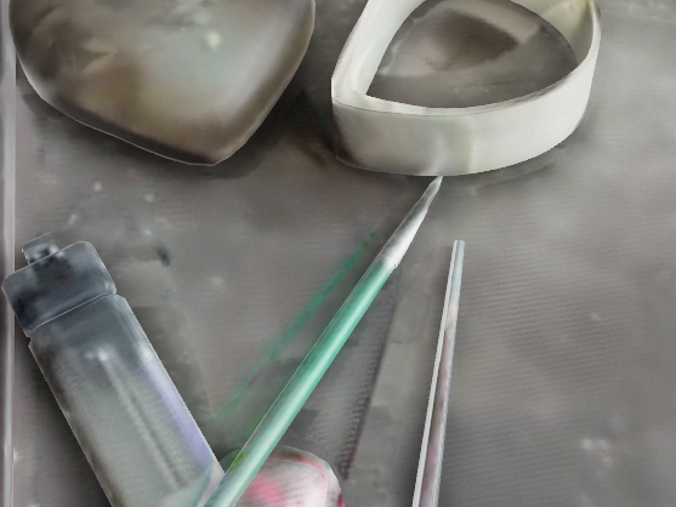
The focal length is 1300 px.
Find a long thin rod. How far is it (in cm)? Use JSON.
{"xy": [437, 431], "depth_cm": 26.9}
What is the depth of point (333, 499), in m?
0.264
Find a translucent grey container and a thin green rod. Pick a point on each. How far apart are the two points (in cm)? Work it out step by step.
Translucent grey container: pixel (120, 389), depth ≈ 26.4 cm
Thin green rod: pixel (285, 414), depth ≈ 25.9 cm
Offset across the image ≈ 3.4 cm
Depth offset = 26.4 − 25.9 = 0.5 cm
Straight-line distance = √(offset across the image² + depth offset²) = √(3.4² + 0.5²) = 3.4 cm
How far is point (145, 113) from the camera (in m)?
0.287
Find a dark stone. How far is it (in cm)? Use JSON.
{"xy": [185, 5], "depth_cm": 29.4}
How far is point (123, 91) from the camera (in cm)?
28.7
